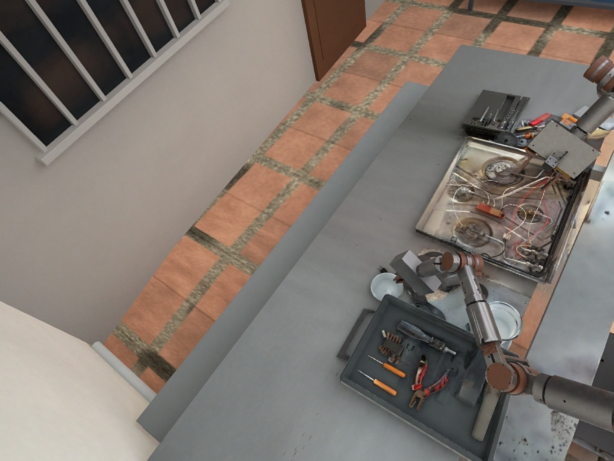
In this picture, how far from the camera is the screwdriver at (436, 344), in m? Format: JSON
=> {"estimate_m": 1.19}
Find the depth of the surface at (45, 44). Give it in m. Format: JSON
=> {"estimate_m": 1.67}
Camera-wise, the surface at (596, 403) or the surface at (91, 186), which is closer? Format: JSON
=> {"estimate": "surface at (596, 403)"}
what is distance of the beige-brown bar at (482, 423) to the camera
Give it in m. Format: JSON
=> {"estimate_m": 1.06}
